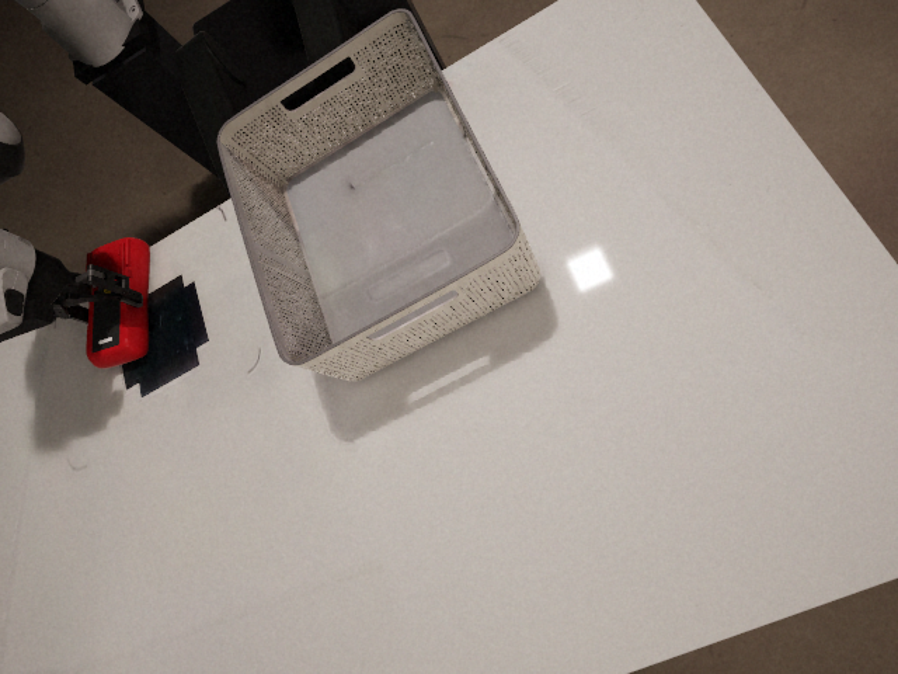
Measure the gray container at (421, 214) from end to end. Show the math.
True span ≈ 38.3 cm
Opposite edges: (290, 78), (428, 343)
Span in pixels = √((428 − 290)² + (343 − 78)²) = 299 px
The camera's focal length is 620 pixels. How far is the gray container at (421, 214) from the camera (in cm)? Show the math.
Depth = focal length × true span ÷ span in pixels = 620 × 38.3 ÷ 299 = 79.4 cm
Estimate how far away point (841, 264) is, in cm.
62.1
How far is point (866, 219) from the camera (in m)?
1.324
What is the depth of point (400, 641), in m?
0.672
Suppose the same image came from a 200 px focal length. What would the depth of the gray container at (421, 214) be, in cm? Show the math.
Depth = focal length × true span ÷ span in pixels = 200 × 38.3 ÷ 299 = 25.6 cm
